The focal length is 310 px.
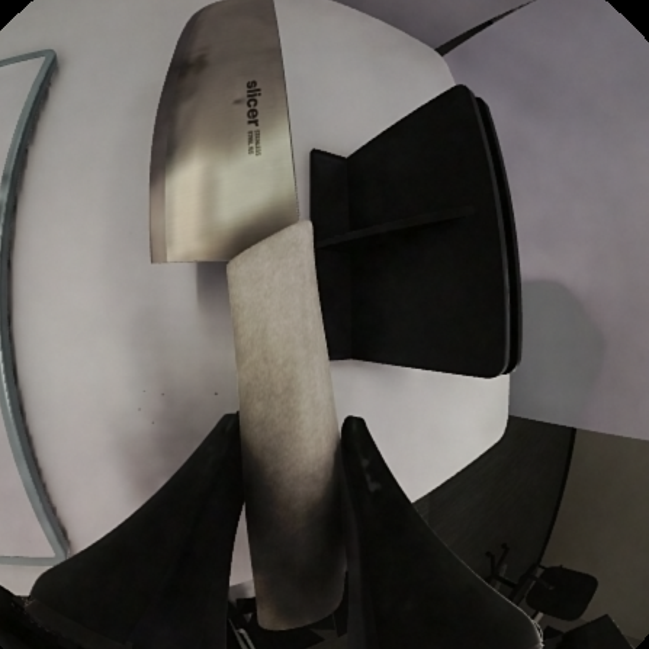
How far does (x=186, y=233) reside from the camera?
81 millimetres

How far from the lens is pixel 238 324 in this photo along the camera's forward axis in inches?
2.98

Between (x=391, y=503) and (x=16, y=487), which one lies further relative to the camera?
(x=16, y=487)

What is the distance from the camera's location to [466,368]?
0.436 ft

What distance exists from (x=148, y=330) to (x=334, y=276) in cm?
12.6

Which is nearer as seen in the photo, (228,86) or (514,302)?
(228,86)

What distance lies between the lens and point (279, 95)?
0.087 meters

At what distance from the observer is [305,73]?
0.680ft

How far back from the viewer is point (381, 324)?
0.189 m

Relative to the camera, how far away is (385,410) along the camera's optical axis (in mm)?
242

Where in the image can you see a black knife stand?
(424,304)

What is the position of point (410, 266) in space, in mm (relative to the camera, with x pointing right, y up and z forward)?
(48, 33, 166)

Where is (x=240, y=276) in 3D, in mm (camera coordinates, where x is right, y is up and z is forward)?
(-22, 13, 77)

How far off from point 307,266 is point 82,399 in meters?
0.157

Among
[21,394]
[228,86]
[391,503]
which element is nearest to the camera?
[391,503]

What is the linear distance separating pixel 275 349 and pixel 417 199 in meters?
0.132

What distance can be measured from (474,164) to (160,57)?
0.234 m

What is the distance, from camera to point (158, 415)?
0.514 ft
